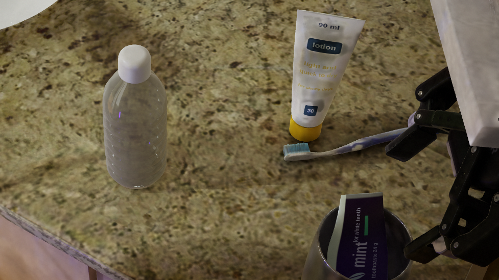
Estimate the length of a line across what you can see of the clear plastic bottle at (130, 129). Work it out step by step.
Real size ≈ 5.8 cm
Edges: (103, 129), (167, 129)
Apparent size = 167 − 103 = 64 px
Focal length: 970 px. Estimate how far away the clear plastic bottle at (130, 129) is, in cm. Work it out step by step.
Distance from the camera = focal length × real size / apparent size = 970 × 5.8 / 64 = 87.9 cm
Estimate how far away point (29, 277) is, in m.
1.036
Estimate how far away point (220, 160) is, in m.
0.959
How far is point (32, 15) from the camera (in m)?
1.287
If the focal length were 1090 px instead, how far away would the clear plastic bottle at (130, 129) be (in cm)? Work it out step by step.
Distance from the camera = focal length × real size / apparent size = 1090 × 5.8 / 64 = 98.8 cm
